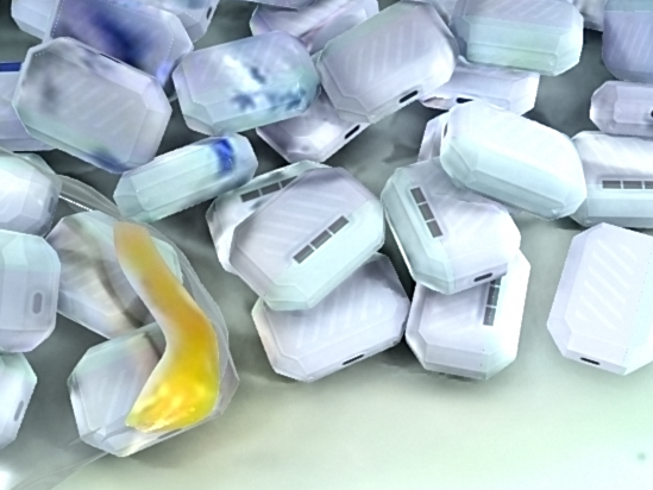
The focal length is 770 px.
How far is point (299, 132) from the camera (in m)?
0.34
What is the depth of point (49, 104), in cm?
31.0
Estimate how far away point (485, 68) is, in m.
0.34
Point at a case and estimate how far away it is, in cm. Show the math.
Location: (318, 214)
Edges: (251, 287), (365, 187)
Span in the image = sqrt((365 - 251)**2 + (287 - 187)**2) = 152 px
Real span ~ 5.8 cm
Distance = focal length * real span / span in the image = 770 * 5.8 / 152 = 29.4 cm
